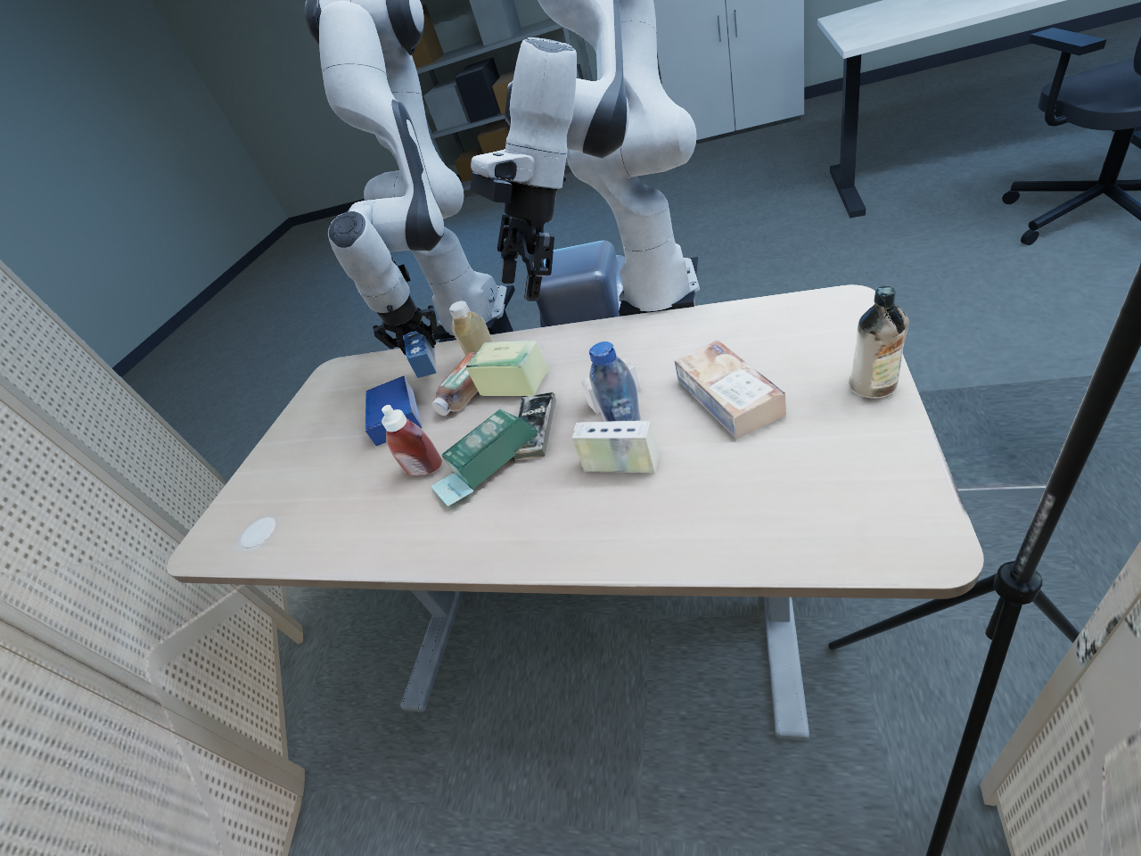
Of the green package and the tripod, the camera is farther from the green package.
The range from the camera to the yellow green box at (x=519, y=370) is 1124 millimetres.
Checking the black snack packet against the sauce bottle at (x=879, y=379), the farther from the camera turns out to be the black snack packet.
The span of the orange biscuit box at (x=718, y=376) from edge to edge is 105 millimetres.
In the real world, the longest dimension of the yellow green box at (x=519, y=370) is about 170 millimetres.
